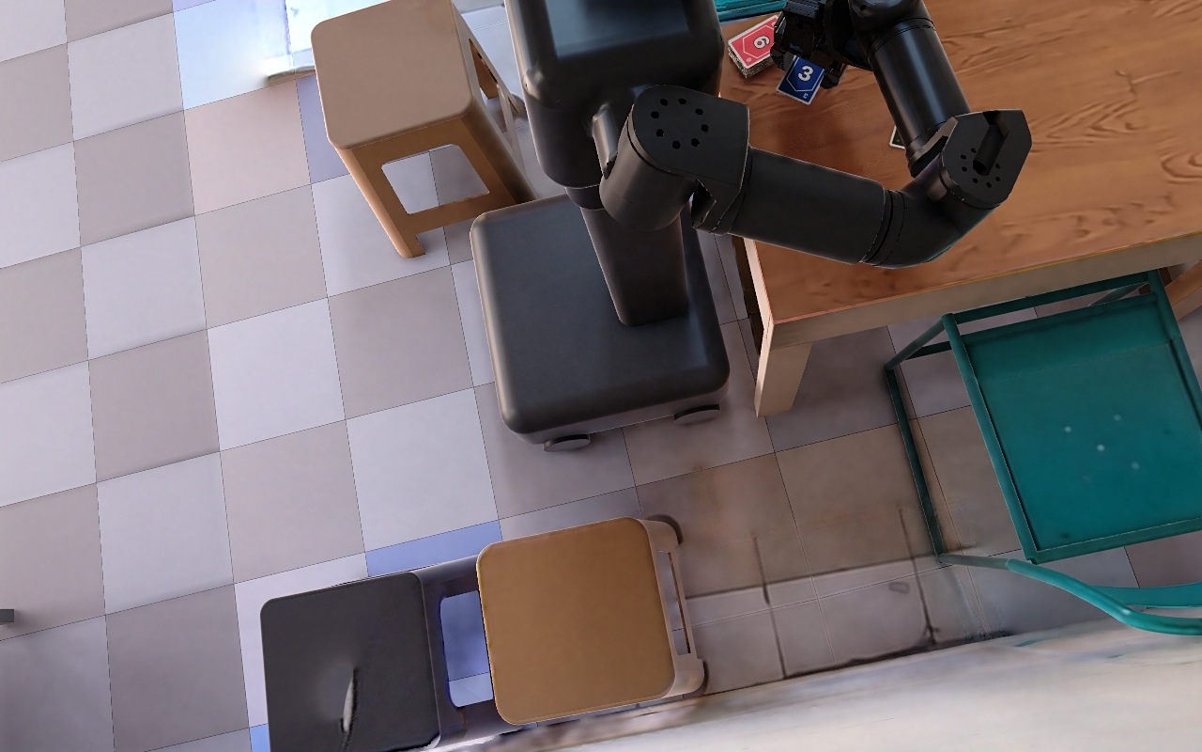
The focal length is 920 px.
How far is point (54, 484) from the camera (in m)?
2.111
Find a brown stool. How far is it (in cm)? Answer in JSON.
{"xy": [603, 617], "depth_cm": 142.8}
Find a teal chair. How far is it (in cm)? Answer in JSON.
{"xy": [1072, 383], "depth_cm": 146.9}
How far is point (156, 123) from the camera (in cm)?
232.7
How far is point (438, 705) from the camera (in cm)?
144.2
